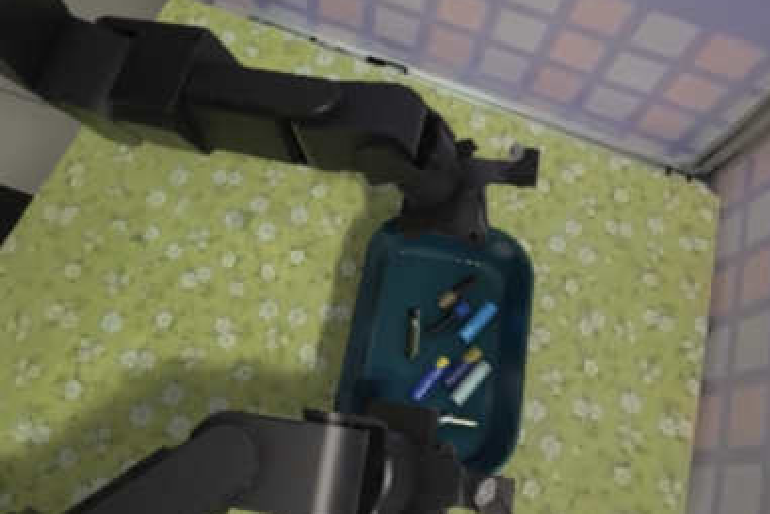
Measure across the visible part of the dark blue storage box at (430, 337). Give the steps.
Real size ~ 16.7 cm
Edge pixels: (351, 320), (527, 358)
Size in pixels = sqrt((527 - 351)**2 + (358 - 320)**2) = 180 px
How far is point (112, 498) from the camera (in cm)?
37.6
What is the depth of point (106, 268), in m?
0.675
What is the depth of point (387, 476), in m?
0.422
